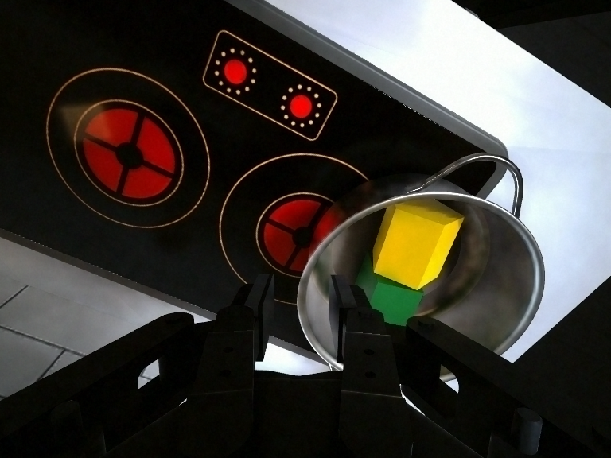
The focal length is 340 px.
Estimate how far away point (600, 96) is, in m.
0.69
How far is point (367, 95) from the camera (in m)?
0.18
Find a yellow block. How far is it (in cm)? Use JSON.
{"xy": [419, 242], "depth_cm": 16.9}
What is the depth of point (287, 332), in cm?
25.1
